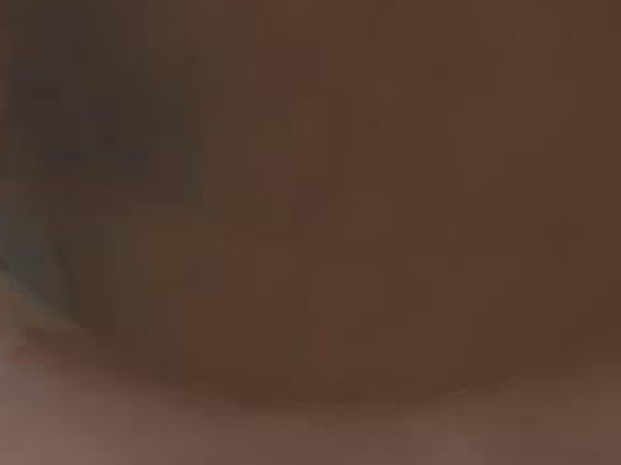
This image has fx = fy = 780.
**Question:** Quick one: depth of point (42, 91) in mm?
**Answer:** It's 183 mm away.

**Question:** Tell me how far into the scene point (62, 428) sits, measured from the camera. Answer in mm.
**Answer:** About 107 mm from the camera.

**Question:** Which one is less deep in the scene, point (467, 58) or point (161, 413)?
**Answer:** Looks like point (161, 413).

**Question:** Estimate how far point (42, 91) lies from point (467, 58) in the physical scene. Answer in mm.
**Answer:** 101 mm

